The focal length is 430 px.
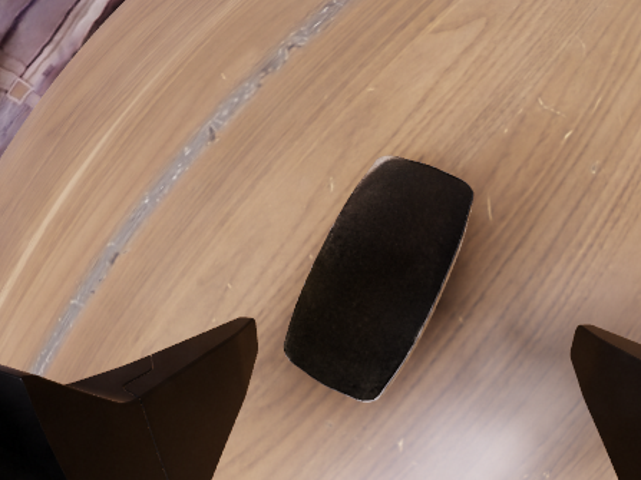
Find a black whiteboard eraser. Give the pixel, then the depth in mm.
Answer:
(336, 321), 189 mm

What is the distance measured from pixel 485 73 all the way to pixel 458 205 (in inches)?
4.01

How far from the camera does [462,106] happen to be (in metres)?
0.227

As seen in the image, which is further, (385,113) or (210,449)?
(385,113)

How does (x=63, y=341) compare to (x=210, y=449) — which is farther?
(x=63, y=341)

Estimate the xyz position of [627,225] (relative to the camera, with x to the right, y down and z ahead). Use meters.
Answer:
(0.156, -0.007, 0.178)

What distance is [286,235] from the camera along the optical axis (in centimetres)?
24.2

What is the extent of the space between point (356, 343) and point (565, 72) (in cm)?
19.7

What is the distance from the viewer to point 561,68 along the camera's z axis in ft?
0.697

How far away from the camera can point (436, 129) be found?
0.750 ft

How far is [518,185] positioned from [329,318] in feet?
0.390

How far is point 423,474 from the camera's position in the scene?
0.594 ft

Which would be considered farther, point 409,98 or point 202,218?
point 202,218

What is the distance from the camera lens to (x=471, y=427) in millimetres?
180

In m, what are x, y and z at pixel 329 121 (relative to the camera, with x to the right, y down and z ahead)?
(0.004, -0.073, 0.254)

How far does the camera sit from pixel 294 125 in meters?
0.262

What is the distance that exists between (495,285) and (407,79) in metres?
0.135

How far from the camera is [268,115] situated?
272 mm
